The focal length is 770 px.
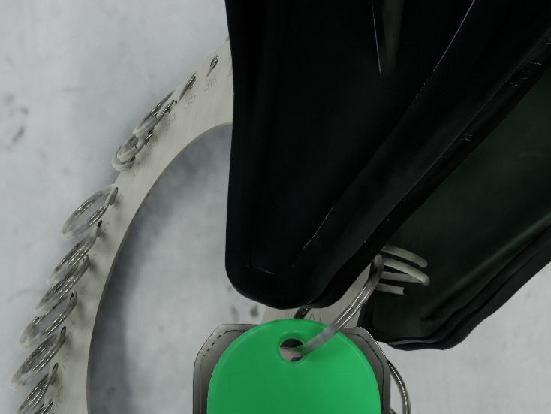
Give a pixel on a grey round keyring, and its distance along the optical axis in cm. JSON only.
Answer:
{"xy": [82, 289], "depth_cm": 23.1}

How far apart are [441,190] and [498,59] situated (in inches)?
1.79

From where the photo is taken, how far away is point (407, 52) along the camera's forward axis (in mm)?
95

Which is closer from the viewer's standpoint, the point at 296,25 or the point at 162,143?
the point at 296,25

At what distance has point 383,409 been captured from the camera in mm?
99

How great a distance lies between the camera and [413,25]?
95 mm

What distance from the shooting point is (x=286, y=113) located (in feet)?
0.35

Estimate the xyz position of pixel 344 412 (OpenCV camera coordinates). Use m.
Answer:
(0.009, 0.025, 0.096)

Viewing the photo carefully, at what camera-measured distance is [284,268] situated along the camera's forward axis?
10.2cm

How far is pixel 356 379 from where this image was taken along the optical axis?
0.10m

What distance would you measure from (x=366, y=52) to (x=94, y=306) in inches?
5.60

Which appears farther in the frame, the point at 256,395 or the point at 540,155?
the point at 540,155

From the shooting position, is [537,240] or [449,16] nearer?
[449,16]

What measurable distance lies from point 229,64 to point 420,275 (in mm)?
108

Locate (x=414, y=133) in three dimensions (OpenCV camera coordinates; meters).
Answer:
(0.016, -0.008, 0.088)

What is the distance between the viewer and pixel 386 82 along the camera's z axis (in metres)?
0.10

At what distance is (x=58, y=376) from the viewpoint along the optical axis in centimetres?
22.1

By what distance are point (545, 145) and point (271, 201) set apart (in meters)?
0.04
